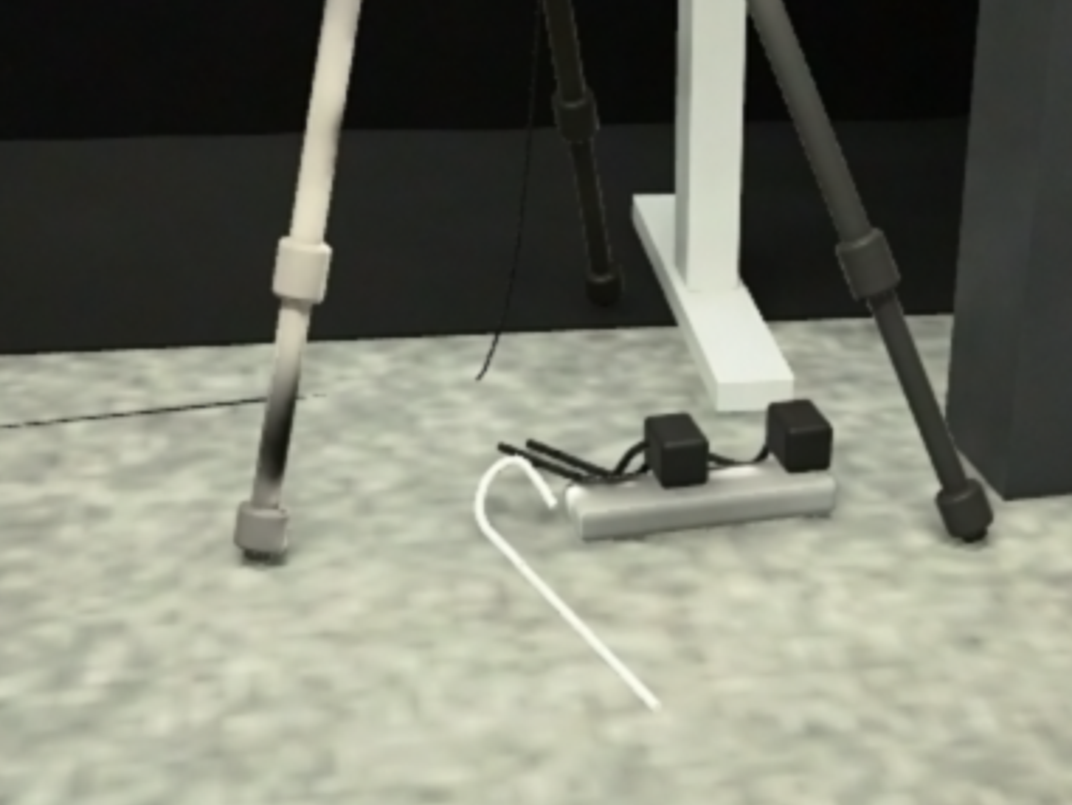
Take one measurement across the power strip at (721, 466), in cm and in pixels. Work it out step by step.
True size ≈ 21.7 cm
Endpoints: (566, 485), (832, 453)
Size in the image = √((832 - 566)² + (485 - 453)²) = 268 px
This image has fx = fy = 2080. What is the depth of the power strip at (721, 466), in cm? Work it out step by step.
Distance = focal length · true size / size in the image = 2080 · 21.7 / 268 = 168.4 cm
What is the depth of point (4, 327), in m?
1.980
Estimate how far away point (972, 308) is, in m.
1.743
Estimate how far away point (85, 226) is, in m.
2.236
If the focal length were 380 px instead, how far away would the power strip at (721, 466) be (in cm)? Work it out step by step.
Distance = focal length · true size / size in the image = 380 · 21.7 / 268 = 30.8 cm
